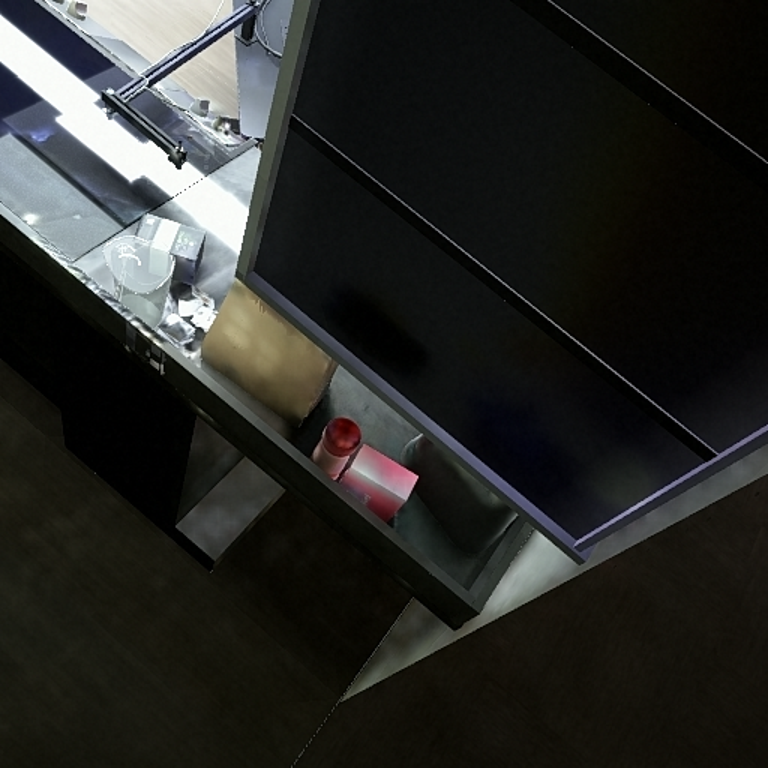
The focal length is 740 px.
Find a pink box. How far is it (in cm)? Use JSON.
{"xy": [390, 482], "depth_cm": 135.3}
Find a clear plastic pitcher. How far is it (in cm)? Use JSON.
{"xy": [141, 255], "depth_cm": 141.8}
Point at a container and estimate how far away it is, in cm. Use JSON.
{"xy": [335, 447], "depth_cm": 135.7}
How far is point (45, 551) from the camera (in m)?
2.08
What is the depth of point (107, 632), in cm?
203.0
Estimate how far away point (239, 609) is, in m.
2.17
